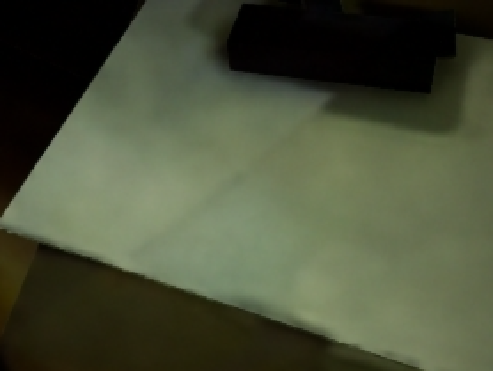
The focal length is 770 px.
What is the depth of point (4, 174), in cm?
108.5
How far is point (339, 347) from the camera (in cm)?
35.9
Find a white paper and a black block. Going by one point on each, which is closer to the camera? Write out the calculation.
White paper: pixel (289, 233), depth ~ 39.5 cm
Black block: pixel (339, 36), depth ~ 43.5 cm
Comparison: 39.5 < 43.5
Closer: white paper
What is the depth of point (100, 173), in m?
0.436
